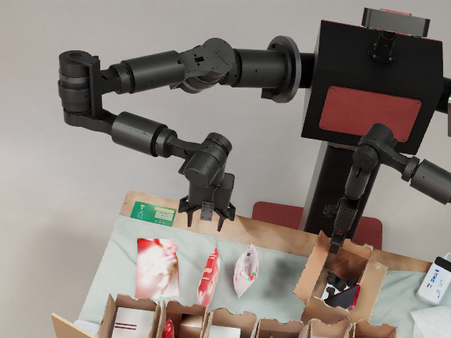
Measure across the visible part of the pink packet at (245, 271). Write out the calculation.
Physical size ≈ 12.8 cm
Edges: (243, 293), (249, 246)
Size in the image = sqrt((249 - 243)^2 + (293 - 246)^2) = 47 px
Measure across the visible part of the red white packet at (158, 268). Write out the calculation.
Physical size ≈ 11.0 cm
Edges: (136, 268), (178, 268)
Size in the image = 178 - 136 = 42 px
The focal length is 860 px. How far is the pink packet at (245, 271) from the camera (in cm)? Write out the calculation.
Distance = focal length * physical size / size in the image = 860 * 12.8 / 47 = 234.2 cm
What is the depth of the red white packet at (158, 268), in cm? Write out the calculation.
Distance = focal length * physical size / size in the image = 860 * 11.0 / 42 = 225.2 cm
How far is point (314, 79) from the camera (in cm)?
209.1
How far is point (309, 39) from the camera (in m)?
3.612
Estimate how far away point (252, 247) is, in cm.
227.3
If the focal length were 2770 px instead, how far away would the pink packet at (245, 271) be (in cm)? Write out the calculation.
Distance = focal length * physical size / size in the image = 2770 * 12.8 / 47 = 754.4 cm
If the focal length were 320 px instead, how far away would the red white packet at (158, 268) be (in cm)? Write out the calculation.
Distance = focal length * physical size / size in the image = 320 * 11.0 / 42 = 83.8 cm
